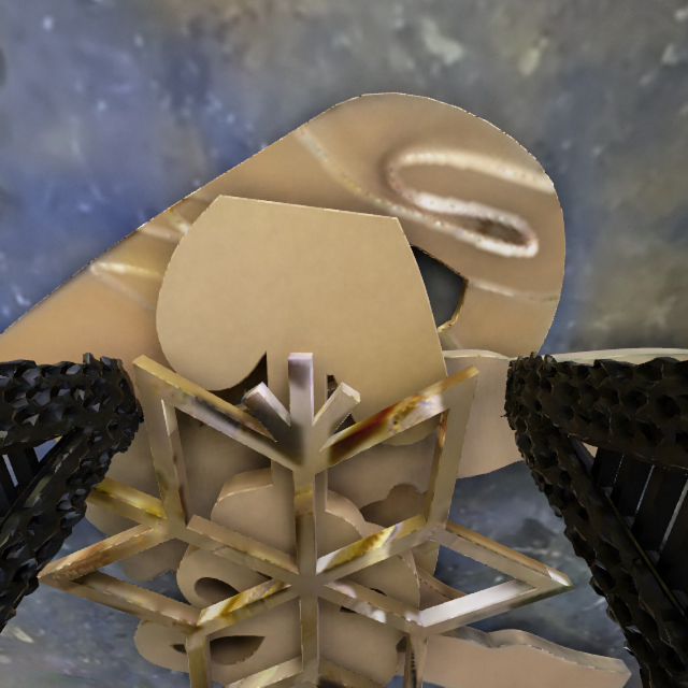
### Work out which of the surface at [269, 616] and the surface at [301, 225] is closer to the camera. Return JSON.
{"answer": "surface at [301, 225]"}

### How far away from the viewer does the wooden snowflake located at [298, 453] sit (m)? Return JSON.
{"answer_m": 0.085}

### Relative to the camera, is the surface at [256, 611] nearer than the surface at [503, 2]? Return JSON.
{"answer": false}

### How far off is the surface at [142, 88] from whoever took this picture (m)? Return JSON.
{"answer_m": 0.080}

